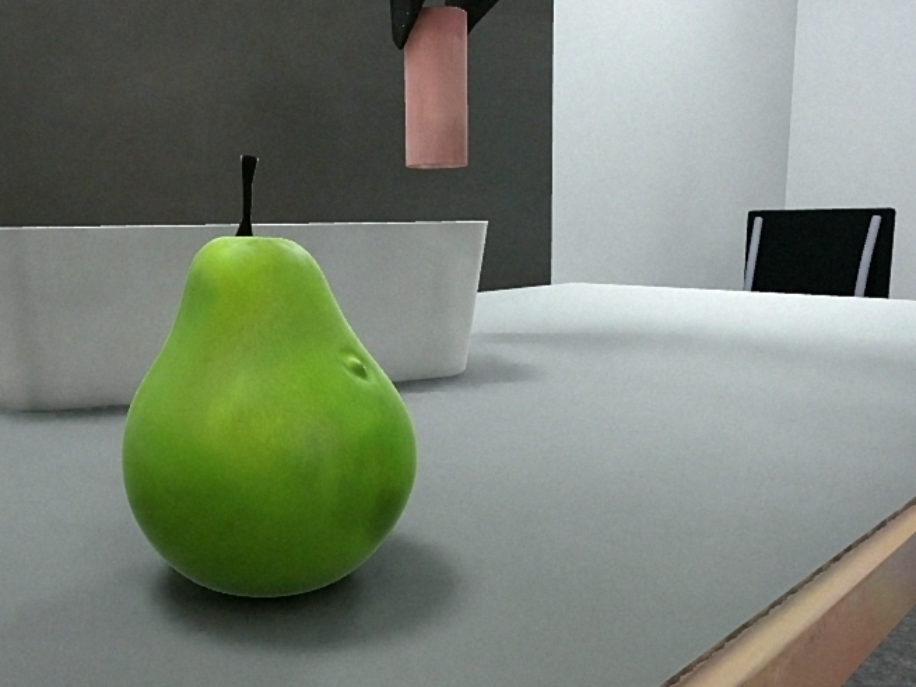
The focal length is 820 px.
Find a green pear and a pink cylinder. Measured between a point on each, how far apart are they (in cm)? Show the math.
Green pear: at (227, 458), depth ≈ 17.0 cm
Pink cylinder: at (434, 44), depth ≈ 55.7 cm
Offset in the image plane ≈ 24.1 cm
Depth offset = 55.7 − 17.0 = 38.7 cm
Total distance = √(offset in the image plane² + depth offset²) = √(24.1² + 38.7²) = 45.6 cm
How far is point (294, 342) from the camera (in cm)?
18.4
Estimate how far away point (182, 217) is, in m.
0.773
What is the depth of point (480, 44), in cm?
103.5
